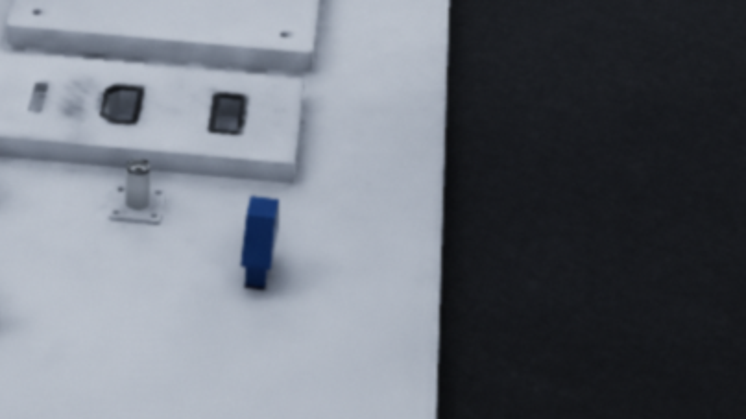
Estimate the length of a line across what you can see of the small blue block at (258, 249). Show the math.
True size ≈ 3.0 cm
Edge pixels: (254, 289), (265, 197)
Apparent size = sqrt((265 - 254)^2 + (289 - 197)^2) = 93 px
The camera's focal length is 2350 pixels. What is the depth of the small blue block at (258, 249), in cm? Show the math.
Depth = focal length * true size / apparent size = 2350 * 3.0 / 93 = 75.8 cm
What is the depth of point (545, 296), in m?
0.77
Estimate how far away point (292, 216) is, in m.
0.78
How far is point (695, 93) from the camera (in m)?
0.86
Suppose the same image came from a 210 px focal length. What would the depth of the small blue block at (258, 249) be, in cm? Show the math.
Depth = focal length * true size / apparent size = 210 * 3.0 / 93 = 6.8 cm
